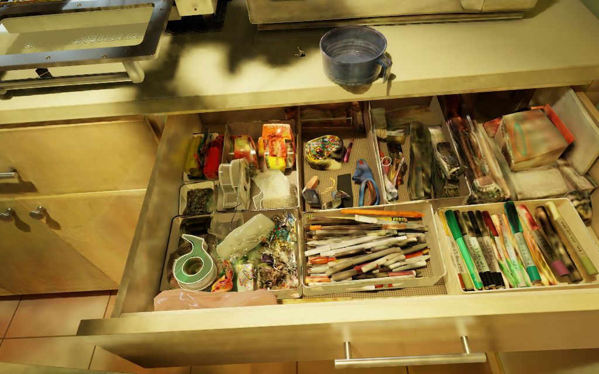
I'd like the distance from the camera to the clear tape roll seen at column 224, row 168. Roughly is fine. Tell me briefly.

Its depth is about 68 cm.

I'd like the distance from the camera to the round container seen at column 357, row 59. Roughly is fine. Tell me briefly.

Its depth is about 63 cm.

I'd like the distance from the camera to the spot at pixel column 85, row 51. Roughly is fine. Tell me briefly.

Its depth is about 59 cm.

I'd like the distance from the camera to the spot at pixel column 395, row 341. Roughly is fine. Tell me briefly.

Its depth is about 50 cm.

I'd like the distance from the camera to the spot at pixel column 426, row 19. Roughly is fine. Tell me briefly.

Its depth is about 68 cm.

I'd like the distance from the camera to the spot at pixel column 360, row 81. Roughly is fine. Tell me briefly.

Its depth is about 58 cm.

